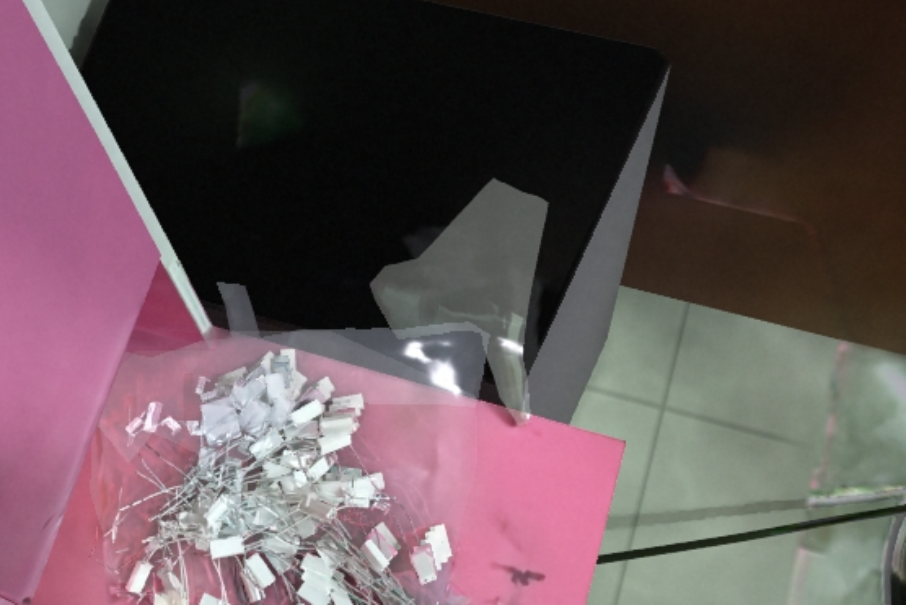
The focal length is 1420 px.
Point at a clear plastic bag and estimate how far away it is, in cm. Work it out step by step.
Position in the image: (460, 282)
Edge pixels: (371, 290), (527, 303)
Size in the image = sqrt((527 - 371)^2 + (303 - 290)^2) = 157 px
Real size: about 10.5 cm
Distance from the camera = focal length * real size / size in the image = 1420 * 10.5 / 157 = 95.0 cm
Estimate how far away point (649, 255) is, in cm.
153.7
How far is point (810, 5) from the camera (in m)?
1.044
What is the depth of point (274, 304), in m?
1.011
